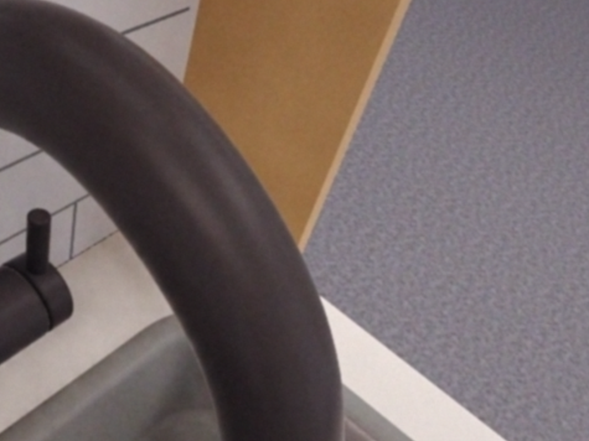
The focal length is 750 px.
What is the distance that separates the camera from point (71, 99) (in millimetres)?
114

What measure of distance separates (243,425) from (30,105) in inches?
2.42

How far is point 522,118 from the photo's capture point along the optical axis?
180.3 centimetres

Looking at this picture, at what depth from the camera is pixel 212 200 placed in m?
0.113

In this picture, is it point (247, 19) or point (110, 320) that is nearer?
point (247, 19)

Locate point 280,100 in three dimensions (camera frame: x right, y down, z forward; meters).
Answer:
(-0.005, -0.046, 0.290)

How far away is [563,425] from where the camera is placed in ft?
3.854

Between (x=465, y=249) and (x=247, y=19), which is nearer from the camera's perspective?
(x=247, y=19)

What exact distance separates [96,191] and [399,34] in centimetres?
188.5

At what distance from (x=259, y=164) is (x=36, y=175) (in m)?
0.088

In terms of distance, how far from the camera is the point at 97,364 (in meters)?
0.292

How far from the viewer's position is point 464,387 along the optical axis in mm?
1174

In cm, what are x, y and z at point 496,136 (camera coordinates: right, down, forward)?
(46.3, -19.0, 171.3)

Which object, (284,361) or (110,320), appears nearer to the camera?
(284,361)

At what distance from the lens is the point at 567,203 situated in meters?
1.607

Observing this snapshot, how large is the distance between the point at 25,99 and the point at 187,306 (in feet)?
0.134

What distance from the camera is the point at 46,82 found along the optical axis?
115mm
